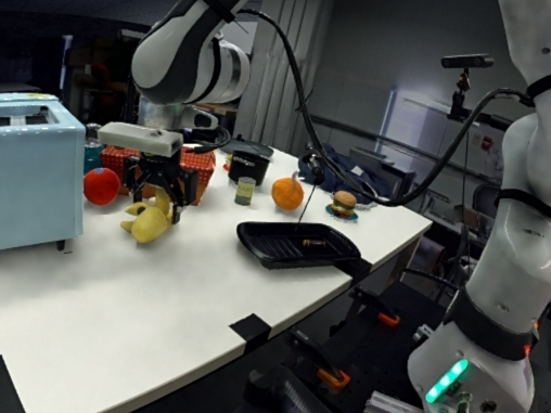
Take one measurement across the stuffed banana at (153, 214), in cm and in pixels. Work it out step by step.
Actual span: about 9.2 cm
Edges: (129, 232), (169, 203)
Span in pixels = sqrt((169 - 129)^2 + (232 - 203)^2) = 49 px
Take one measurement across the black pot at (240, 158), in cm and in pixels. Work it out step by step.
Actual span: about 10.5 cm
Edges: (230, 165), (265, 173)
Span in pixels = sqrt((265 - 230)^2 + (173 - 165)^2) = 36 px
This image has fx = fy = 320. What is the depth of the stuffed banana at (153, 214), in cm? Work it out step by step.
Depth = focal length * actual span / span in pixels = 320 * 9.2 / 49 = 60.1 cm
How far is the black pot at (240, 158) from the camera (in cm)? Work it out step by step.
Depth = focal length * actual span / span in pixels = 320 * 10.5 / 36 = 93.3 cm
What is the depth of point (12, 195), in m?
0.368
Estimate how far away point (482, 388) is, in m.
0.285
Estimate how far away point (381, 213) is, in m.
1.017
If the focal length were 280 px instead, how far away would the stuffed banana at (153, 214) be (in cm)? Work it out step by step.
Depth = focal length * actual span / span in pixels = 280 * 9.2 / 49 = 52.6 cm
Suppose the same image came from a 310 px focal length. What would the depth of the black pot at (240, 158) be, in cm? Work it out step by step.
Depth = focal length * actual span / span in pixels = 310 * 10.5 / 36 = 90.4 cm
